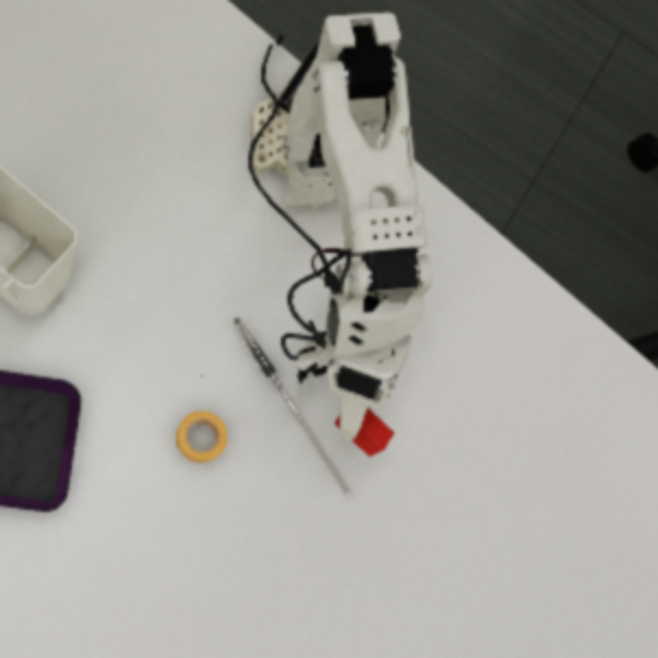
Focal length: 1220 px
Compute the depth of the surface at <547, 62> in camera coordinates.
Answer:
Depth: 200.0 centimetres.
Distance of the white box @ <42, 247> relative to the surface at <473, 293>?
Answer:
It comes to 37.6 centimetres.
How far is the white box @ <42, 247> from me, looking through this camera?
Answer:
It's roughly 101.0 centimetres from the lens.
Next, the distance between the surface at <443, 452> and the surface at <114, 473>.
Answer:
approx 28.3 centimetres
